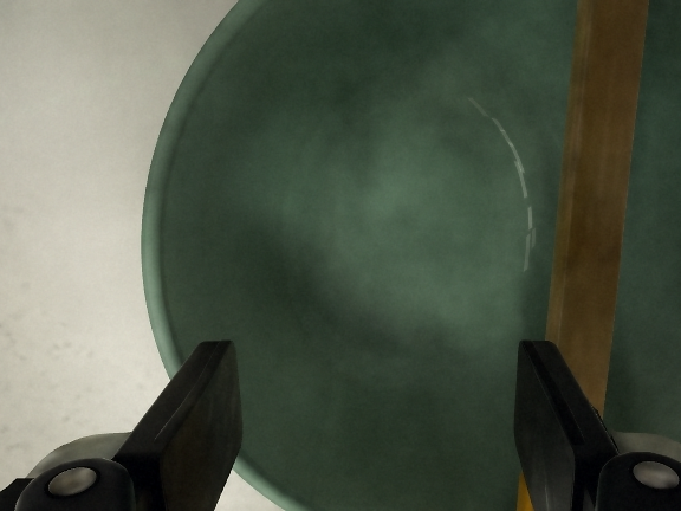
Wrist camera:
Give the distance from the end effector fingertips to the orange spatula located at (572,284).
About 2.2 inches.
